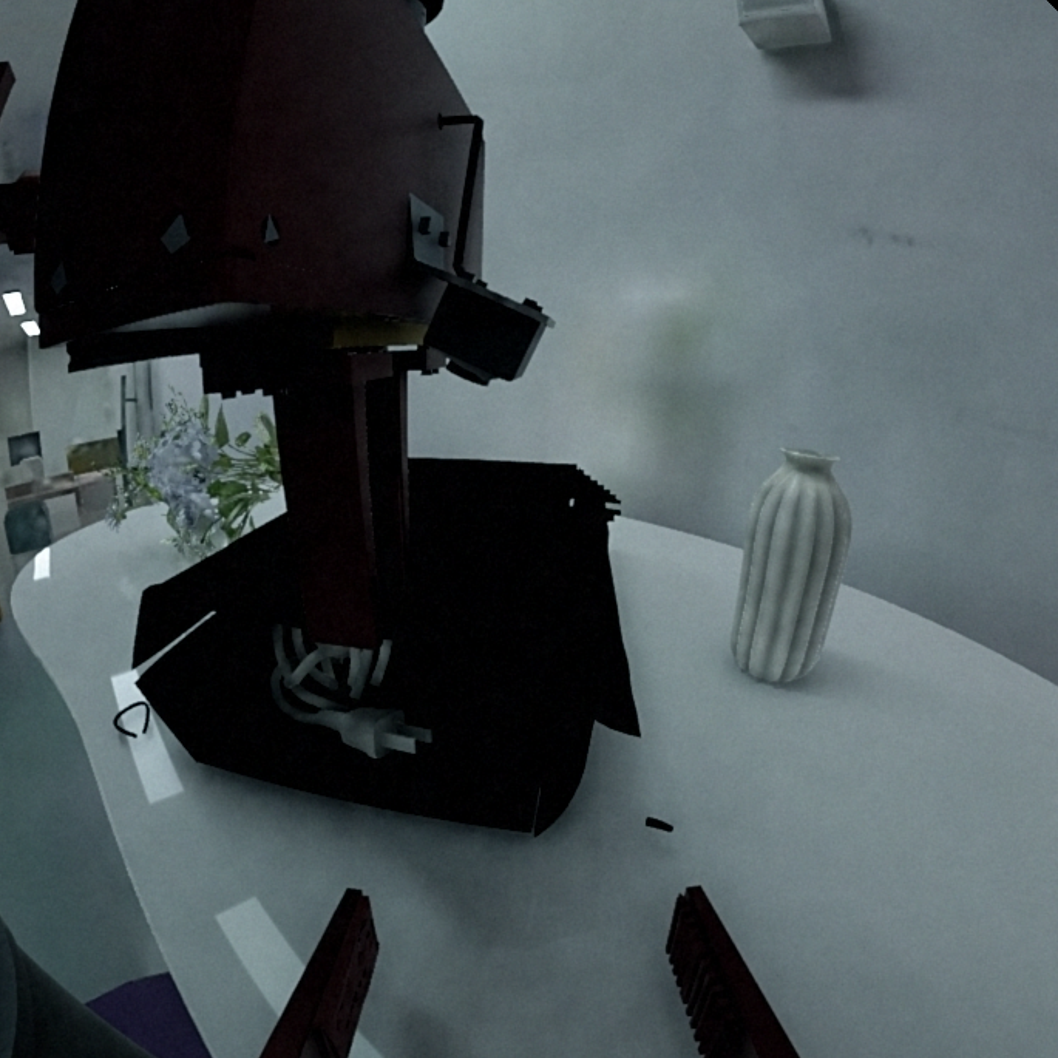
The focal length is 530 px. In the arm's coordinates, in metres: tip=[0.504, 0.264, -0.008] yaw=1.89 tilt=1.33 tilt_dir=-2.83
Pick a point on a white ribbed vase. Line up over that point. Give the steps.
White ribbed vase: pixel (791, 562)
Going straight down, the gripper lands at: (520, 980)
Error right in the image ~ 0.137 m
Error up in the image ~ 0.158 m
Image right, in the arm's axes = (cos(yaw), sin(yaw)) = (cos(1.89), sin(1.89)) = (-0.314, 0.949)
Image up, in the arm's axes = (-sin(yaw), cos(yaw)) = (-0.949, -0.314)
Move = error right * image right + error up * image up = 0.137 * (-0.314, 0.949) + 0.158 * (-0.949, -0.314) = (-0.193, 0.080) m
New position = tip + move = (0.504, 0.264) + (-0.193, 0.080) = (0.311, 0.344) m
Distance to move = sqrt((-0.193)**2 + 0.080**2) = 0.209 m
Already lined up (within 0.02 m)? 0.209 >= 0.02, so no
